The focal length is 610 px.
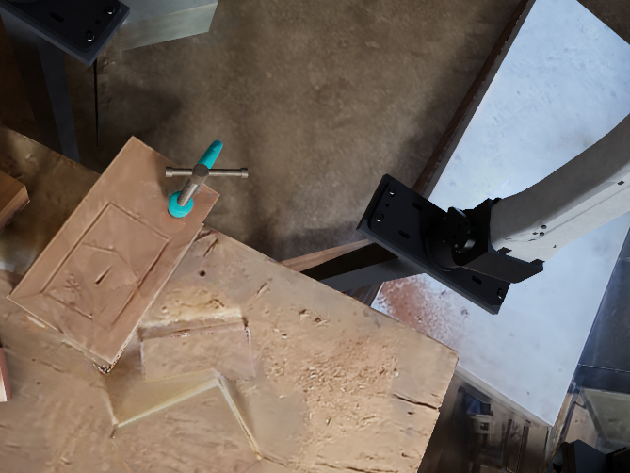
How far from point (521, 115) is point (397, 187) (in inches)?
44.95

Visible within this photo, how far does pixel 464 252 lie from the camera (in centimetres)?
62.3

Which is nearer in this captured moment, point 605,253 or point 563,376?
point 563,376

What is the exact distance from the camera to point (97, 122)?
3.986ft

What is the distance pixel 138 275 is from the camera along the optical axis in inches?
23.15

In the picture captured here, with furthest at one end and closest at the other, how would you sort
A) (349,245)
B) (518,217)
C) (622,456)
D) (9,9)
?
(349,245), (9,9), (518,217), (622,456)

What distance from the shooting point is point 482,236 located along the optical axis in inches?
23.73

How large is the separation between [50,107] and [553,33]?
4.884 ft

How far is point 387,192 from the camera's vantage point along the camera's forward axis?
0.73m

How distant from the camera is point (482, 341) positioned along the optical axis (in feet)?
5.12

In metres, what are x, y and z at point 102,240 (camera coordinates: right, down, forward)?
(-0.203, 0.004, 0.583)

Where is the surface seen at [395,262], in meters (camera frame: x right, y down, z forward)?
(0.110, 0.035, 0.824)

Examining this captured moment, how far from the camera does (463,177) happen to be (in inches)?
63.97

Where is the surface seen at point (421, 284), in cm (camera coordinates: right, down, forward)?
(26.9, 12.0, 153.2)

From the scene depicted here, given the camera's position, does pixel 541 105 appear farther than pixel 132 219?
Yes

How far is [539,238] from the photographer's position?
557 millimetres

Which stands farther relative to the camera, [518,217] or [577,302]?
[577,302]

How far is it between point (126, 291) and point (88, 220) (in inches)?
3.05

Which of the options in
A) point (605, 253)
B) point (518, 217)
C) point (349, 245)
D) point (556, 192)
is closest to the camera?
point (556, 192)

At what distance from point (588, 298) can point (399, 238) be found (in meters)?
1.19

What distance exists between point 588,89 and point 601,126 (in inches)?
4.67

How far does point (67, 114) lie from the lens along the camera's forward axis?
1022mm

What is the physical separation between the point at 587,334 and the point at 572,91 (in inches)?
28.16
